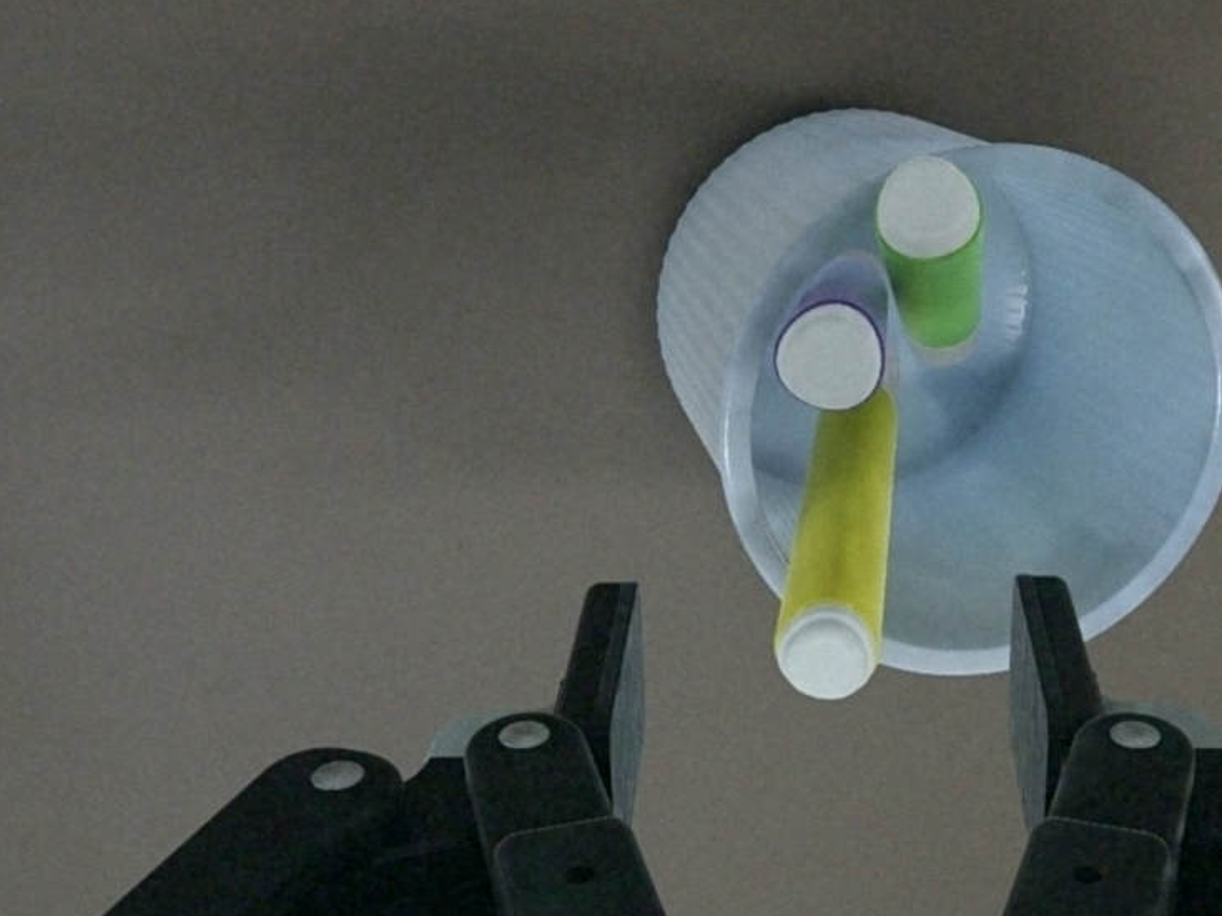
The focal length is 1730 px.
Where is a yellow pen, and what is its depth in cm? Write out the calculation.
Location: (820, 576)
Edge pixels: (795, 537), (887, 545)
Apparent size = √((887 − 795)² + (545 − 537)²) = 92 px
Real size ≈ 1.5 cm
Distance = focal length × real size ÷ apparent size = 1730 × 1.5 ÷ 92 = 28.2 cm
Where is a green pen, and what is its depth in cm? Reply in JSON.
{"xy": [916, 198], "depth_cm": 24.0}
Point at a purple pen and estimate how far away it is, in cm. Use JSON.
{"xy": [820, 368], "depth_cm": 23.5}
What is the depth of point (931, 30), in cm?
36.2
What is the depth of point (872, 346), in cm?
23.7
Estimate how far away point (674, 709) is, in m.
0.396
